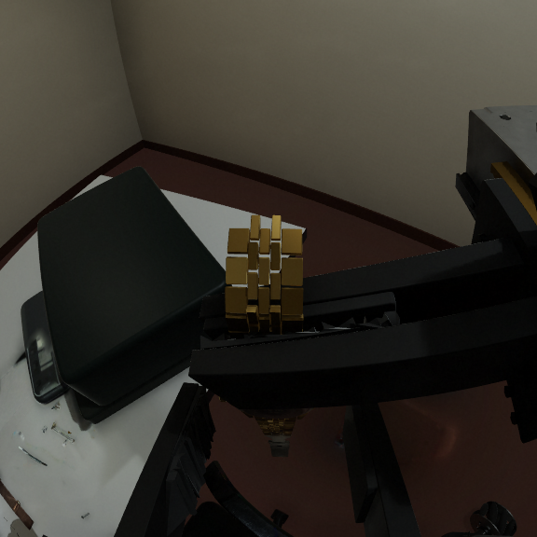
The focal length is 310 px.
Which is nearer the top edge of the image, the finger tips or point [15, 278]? Point [15, 278] is closer to the top edge than the finger tips.
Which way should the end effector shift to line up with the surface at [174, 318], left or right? I'm going with left.
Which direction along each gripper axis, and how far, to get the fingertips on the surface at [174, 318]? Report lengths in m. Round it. Go 0.14 meters to the left, 0.09 meters down and 0.23 meters forward.
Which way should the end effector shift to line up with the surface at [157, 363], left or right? I'm going with left.
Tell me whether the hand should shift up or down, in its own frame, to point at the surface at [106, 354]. It's down.
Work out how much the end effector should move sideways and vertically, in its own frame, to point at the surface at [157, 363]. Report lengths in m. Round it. To line the gripper up with the surface at [157, 363] in its own frame, it should move 0.18 meters to the left and 0.16 meters down.
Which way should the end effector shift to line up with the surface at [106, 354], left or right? I'm going with left.
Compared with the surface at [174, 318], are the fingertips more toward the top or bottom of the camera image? The fingertips are nearer the bottom of the camera image than the surface at [174, 318].
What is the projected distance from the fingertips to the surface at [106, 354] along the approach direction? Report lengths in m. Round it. 0.18 meters more.
